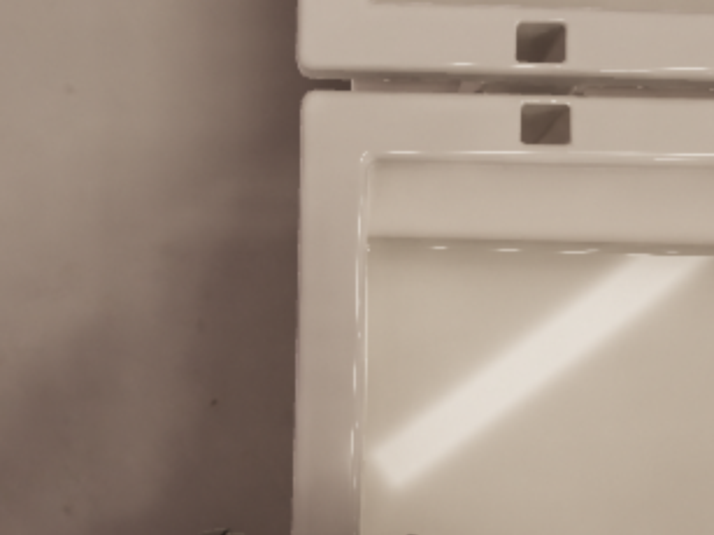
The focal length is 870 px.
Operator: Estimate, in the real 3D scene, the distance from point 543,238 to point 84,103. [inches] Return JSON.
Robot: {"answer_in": 4.3}
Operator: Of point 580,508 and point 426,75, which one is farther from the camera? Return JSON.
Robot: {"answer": "point 580,508"}
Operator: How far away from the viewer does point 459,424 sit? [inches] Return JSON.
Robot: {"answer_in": 7.7}
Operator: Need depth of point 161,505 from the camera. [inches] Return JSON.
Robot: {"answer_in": 7.7}
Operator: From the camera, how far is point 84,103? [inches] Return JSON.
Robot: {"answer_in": 8.0}
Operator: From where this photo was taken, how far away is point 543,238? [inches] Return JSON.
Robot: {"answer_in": 7.7}
